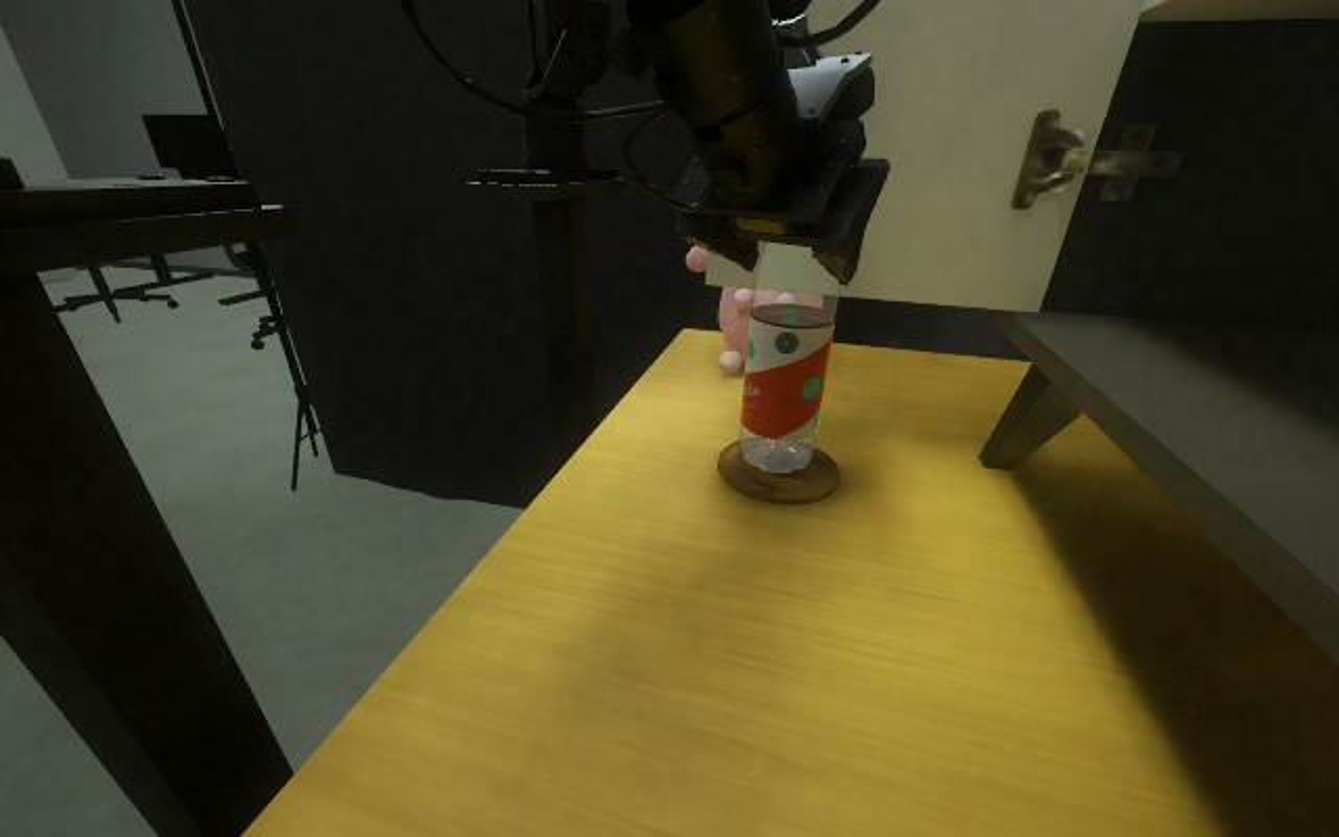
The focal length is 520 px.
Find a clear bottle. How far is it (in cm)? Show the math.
Position in the image: (783, 302)
Edges: (747, 353), (828, 365)
Apparent span = √((828 − 747)² + (365 − 353)²) = 82 px
Actual span ≈ 6.1 cm
Depth = focal length × actual span / apparent span = 520 × 6.1 / 82 = 38.7 cm
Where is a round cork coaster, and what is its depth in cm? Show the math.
Position in the image: (800, 486)
Edges: (717, 468), (838, 481)
Apparent span = √((838 − 717)² + (481 − 468)²) = 122 px
Actual span ≈ 9.9 cm
Depth = focal length × actual span / apparent span = 520 × 9.9 / 122 = 42.2 cm
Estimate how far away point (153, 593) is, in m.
0.217
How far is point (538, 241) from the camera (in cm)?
56.4
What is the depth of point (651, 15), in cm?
21.9
